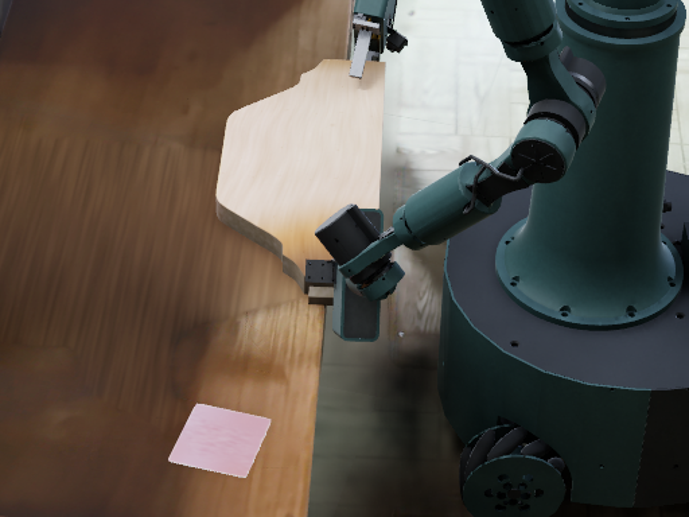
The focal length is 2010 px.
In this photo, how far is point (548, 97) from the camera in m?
1.999

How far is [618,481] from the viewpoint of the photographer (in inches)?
102.48

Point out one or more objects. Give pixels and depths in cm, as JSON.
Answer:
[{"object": "pink square", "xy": [217, 439], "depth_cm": 225.2}]

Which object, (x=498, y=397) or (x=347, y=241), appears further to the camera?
(x=498, y=397)

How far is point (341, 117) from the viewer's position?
2.695 m

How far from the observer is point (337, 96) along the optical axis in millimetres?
2734

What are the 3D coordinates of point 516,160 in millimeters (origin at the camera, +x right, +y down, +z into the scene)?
(170, -97, 1986)

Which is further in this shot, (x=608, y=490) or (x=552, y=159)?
(x=608, y=490)

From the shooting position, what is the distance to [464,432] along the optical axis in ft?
8.877

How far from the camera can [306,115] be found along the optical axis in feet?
8.852

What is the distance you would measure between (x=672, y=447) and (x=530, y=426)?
182 mm

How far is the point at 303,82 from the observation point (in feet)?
9.047

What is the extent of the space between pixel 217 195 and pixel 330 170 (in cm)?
15.5

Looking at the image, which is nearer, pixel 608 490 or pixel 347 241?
pixel 347 241

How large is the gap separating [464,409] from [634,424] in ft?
0.829

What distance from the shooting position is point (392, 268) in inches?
85.65

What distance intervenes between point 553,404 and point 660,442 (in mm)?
145

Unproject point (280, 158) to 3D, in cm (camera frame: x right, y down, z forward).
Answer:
(-8.4, -13.1, 262.1)
